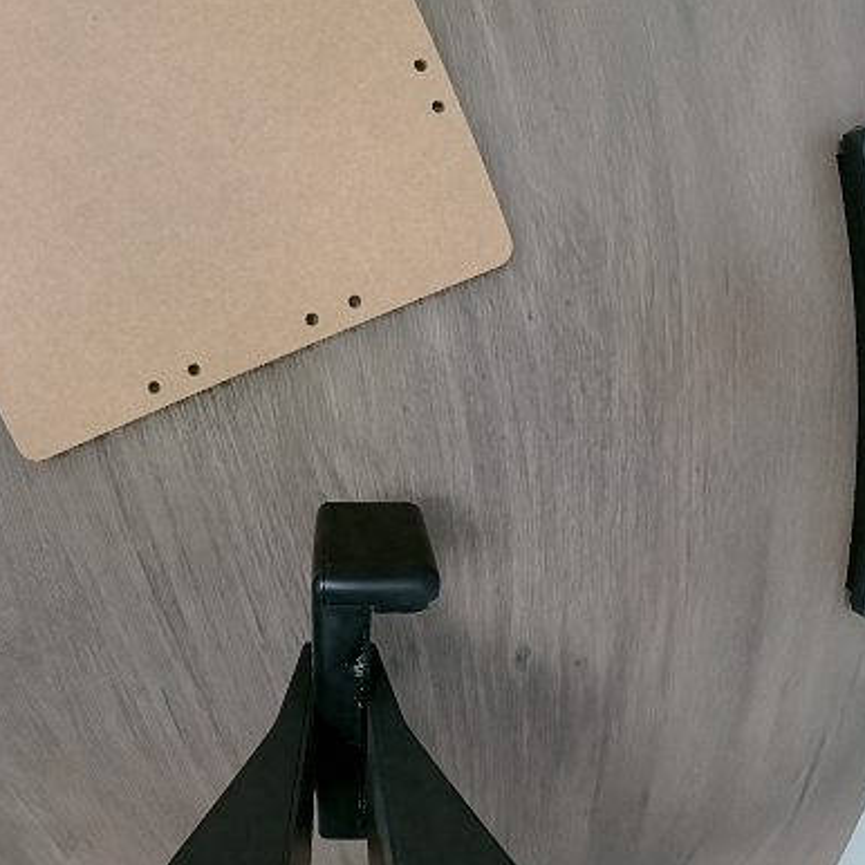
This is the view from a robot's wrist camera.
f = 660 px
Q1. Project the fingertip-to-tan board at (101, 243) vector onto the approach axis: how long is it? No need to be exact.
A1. 4 cm

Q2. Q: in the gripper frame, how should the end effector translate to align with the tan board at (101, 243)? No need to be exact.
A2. Left by 6 cm; up by 9 cm

